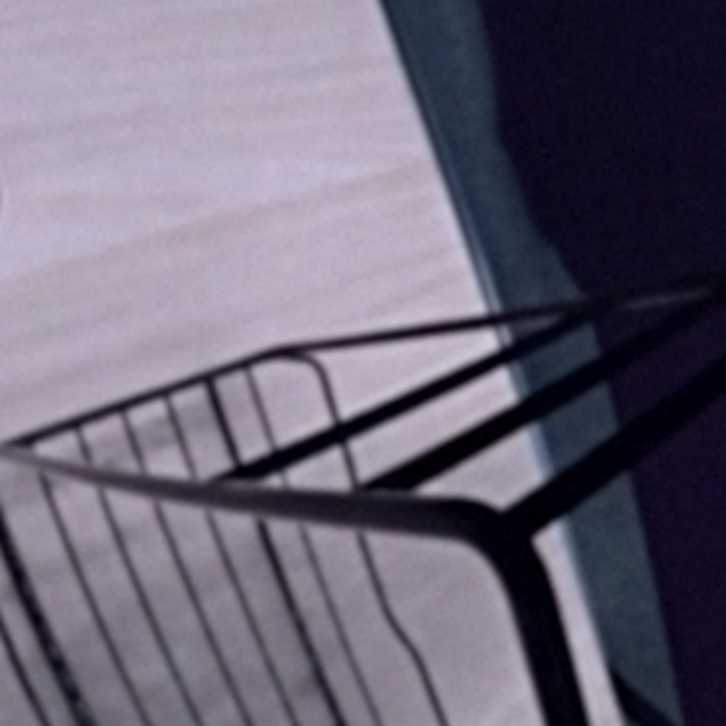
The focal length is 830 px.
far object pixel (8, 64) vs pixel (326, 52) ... Pixel (326, 52).
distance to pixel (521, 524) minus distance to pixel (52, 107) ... -9.5 inches.
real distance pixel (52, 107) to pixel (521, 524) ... 11.9 inches.
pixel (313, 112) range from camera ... 15.2 inches.
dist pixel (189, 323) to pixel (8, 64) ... 5.1 inches.
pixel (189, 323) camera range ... 13.3 inches.
